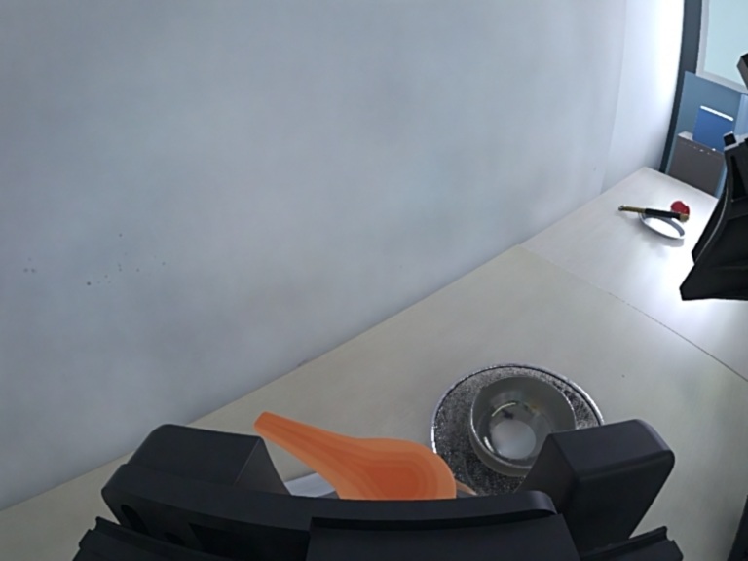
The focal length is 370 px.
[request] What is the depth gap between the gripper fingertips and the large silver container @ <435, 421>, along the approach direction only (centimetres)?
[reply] Approx. 22.6 cm
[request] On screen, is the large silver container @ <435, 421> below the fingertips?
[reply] Nope
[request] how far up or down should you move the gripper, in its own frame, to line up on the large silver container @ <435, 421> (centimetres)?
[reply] 14.5 cm down
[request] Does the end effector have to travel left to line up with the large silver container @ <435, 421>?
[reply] Nope
